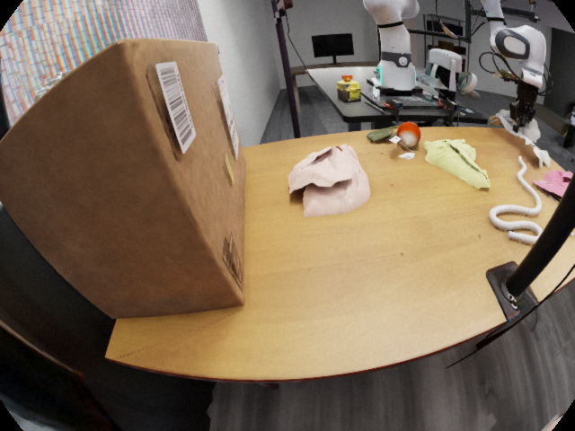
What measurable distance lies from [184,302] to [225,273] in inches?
3.43

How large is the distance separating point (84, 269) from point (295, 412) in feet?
3.314

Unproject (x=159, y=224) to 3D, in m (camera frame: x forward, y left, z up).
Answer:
(0.187, 0.113, -0.008)

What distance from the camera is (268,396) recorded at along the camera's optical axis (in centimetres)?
84.2

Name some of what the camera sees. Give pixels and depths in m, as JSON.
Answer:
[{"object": "radish plush toy", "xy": [409, 135], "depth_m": 0.497}, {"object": "white cloth", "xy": [527, 131], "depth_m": 0.429}, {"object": "pale pink cloth", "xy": [323, 171], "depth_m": 0.407}, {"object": "yellow-green cloth", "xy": [461, 157], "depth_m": 0.421}, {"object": "cardboard box", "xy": [119, 135], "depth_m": 0.130}, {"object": "thick white rope", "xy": [519, 210], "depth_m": 0.300}]

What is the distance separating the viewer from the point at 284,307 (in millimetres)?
287

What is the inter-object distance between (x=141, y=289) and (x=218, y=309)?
0.108 metres

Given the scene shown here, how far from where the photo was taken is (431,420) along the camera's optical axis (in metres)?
0.599

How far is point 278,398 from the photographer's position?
0.831 meters

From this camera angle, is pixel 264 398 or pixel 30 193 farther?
pixel 264 398

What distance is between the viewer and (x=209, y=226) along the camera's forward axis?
0.228 m

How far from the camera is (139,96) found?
0.119 metres

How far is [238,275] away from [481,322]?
326mm

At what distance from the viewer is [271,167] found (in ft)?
1.814

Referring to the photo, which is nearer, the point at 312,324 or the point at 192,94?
the point at 192,94

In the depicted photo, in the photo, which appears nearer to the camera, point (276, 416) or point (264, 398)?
point (276, 416)

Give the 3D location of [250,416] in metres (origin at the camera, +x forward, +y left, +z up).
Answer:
(0.773, 0.167, -0.899)

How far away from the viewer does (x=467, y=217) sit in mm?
333
